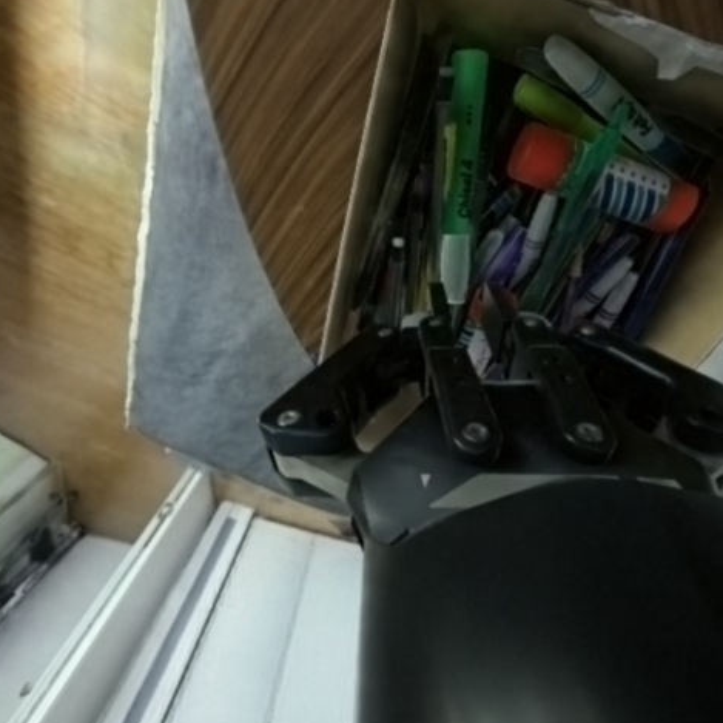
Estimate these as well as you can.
the writing implement @ (433,269) depth (meters) = 0.218
the marker @ (577,68) depth estimate (meters) = 0.138
farther from viewpoint the point at (210,346) vs the glue stick @ (654,190) = point at (210,346)
real distance the point at (205,73) to the writing implement @ (433,269) (meters) = 0.187
viewer distance to the point at (346,440) (meters) = 0.088
